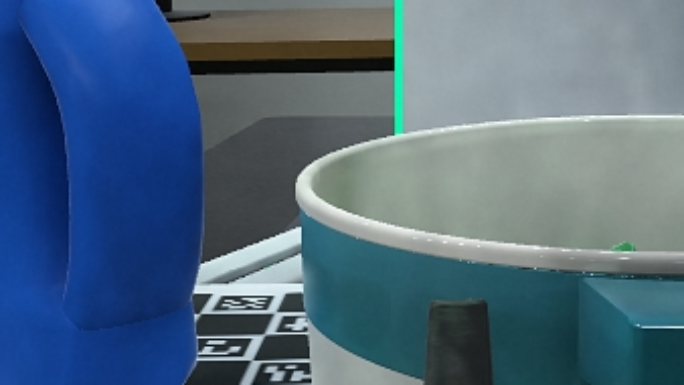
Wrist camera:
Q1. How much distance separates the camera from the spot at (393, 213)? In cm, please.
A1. 26.8

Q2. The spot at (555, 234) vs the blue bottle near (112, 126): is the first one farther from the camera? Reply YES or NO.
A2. YES

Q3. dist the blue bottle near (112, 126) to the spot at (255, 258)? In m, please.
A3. 0.210

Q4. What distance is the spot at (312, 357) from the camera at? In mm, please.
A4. 223

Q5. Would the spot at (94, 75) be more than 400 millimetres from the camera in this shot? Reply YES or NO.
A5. NO

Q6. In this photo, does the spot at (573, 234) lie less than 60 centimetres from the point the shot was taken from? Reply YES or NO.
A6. YES

